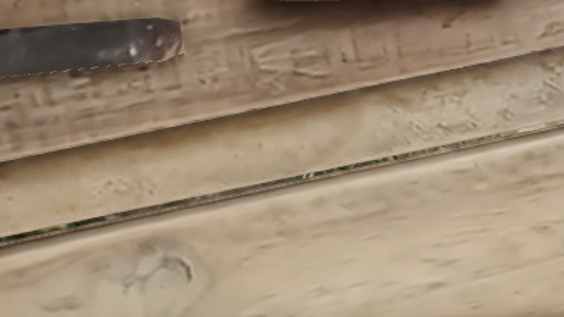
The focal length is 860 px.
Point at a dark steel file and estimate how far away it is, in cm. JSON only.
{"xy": [0, 55], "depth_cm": 25.9}
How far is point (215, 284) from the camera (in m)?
0.29
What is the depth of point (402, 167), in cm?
30.9
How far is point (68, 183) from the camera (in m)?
0.28
